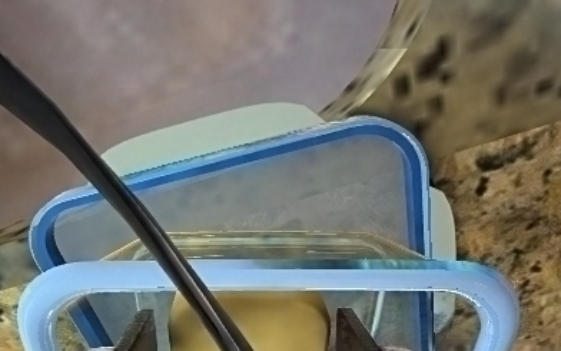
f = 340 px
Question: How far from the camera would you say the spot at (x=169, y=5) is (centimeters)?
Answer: Its depth is about 33.1cm.

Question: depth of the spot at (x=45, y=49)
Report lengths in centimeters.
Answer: The depth is 32.8cm.

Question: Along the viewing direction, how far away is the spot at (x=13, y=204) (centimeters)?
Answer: I'd estimate 22.3cm.

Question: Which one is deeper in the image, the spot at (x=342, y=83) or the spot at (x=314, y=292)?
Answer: The spot at (x=342, y=83).

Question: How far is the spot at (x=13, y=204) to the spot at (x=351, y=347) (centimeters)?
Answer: It comes to 24.6cm.

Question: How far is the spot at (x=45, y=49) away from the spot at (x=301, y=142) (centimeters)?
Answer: Around 33.4cm.

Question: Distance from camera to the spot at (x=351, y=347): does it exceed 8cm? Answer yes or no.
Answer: yes

